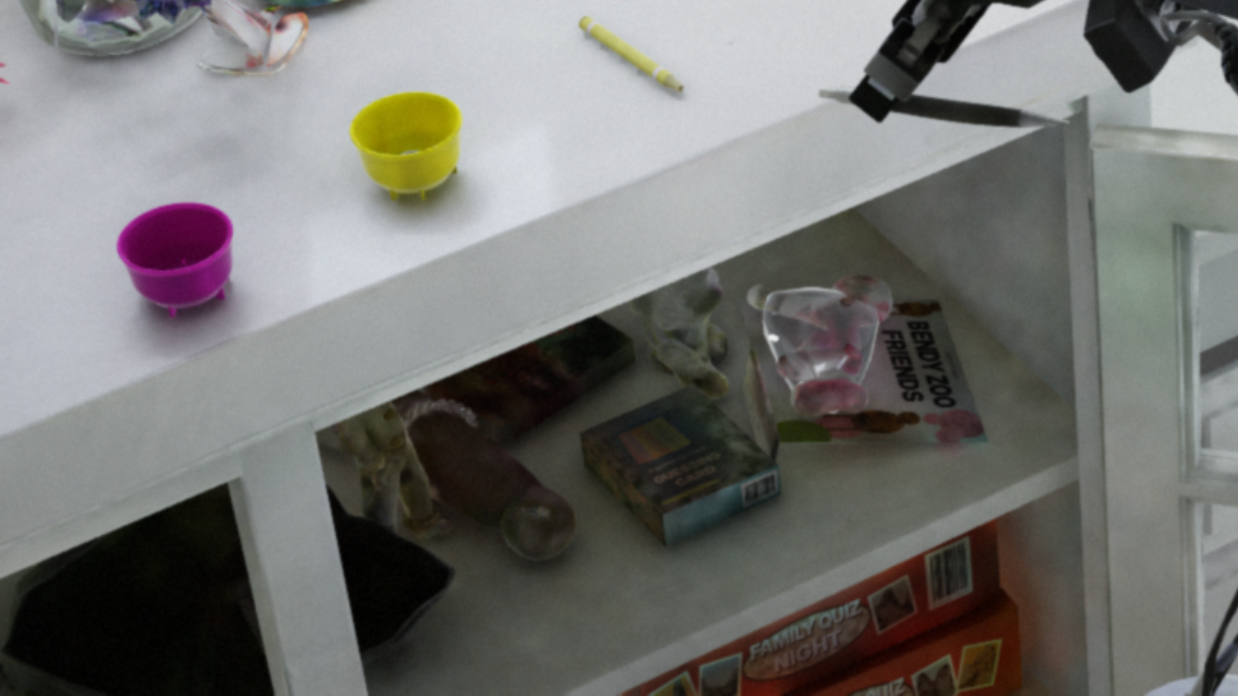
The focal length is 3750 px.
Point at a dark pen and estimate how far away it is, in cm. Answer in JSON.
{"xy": [939, 110], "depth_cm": 193.4}
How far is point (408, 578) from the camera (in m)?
2.212
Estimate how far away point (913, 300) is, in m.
2.509
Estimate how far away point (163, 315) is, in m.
1.925
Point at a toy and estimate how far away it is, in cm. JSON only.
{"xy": [858, 388], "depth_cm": 238.6}
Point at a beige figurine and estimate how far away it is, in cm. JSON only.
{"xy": [370, 438], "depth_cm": 228.1}
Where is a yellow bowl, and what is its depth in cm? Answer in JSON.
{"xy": [405, 119], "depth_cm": 201.1}
